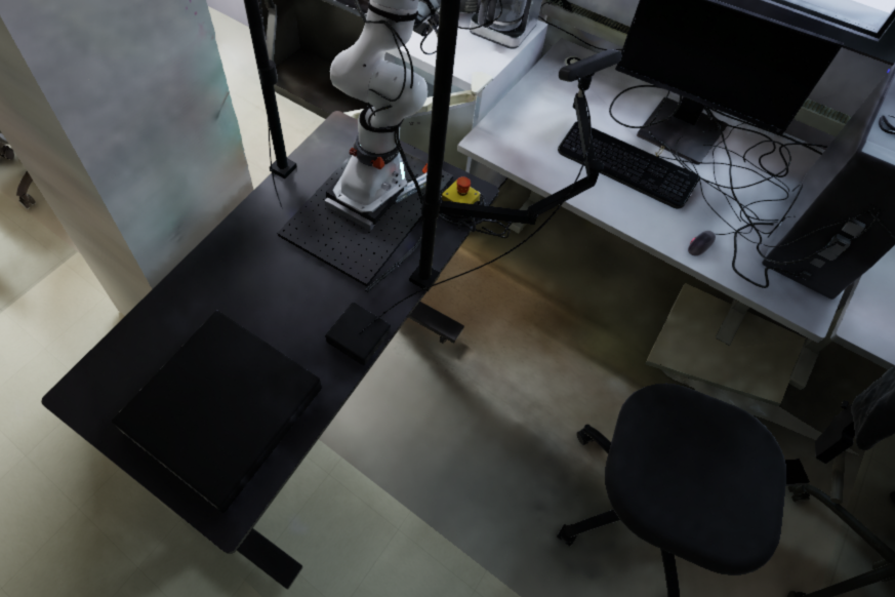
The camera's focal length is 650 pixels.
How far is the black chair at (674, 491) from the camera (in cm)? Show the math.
Actual span ~ 67.5 cm
Endpoints: (588, 423), (765, 563)
Span in the image = sqrt((765 - 588)**2 + (563 - 423)**2) = 226 px
Distance from the camera = focal length * actual span / span in the image = 650 * 67.5 / 226 = 194.1 cm
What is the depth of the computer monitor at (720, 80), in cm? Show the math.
Actual span ~ 52.8 cm
Endpoints: (694, 161), (744, 9)
Span in the image = sqrt((744 - 694)**2 + (161 - 9)**2) = 160 px
Distance from the camera = focal length * actual span / span in the image = 650 * 52.8 / 160 = 214.5 cm
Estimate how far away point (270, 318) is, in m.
1.669
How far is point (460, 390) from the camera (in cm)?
248.3
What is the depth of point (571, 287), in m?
2.752
